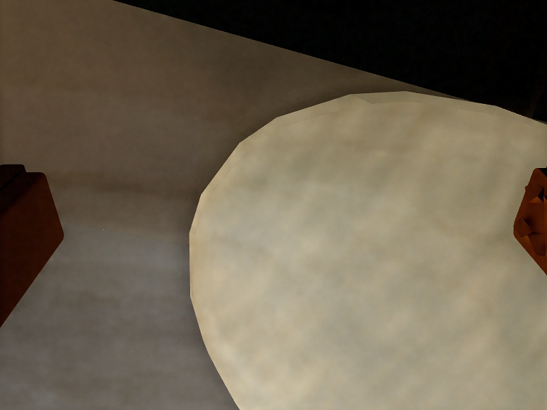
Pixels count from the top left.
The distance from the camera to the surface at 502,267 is 82 mm.
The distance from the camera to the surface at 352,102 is 91 mm.
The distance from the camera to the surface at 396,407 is 88 mm.
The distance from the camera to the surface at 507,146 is 85 mm.
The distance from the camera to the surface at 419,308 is 83 mm.
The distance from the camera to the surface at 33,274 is 61 mm.
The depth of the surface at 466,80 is 630 mm.
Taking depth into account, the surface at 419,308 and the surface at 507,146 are 36 mm apart.
